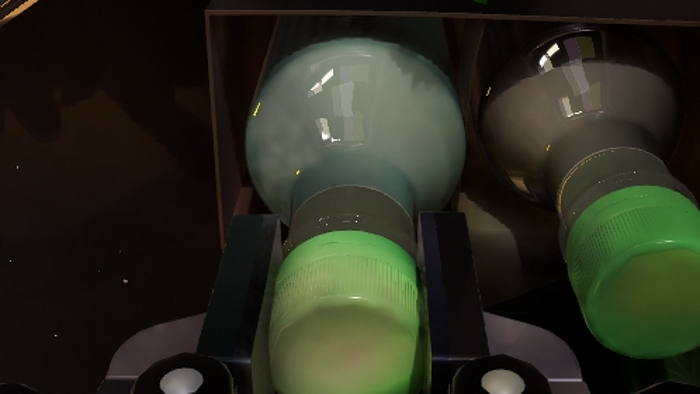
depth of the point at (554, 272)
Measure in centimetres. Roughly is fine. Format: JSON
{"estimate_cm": 19}
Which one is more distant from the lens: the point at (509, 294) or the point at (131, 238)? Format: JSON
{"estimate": "point at (131, 238)"}
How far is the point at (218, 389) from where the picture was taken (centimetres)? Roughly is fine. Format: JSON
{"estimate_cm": 10}
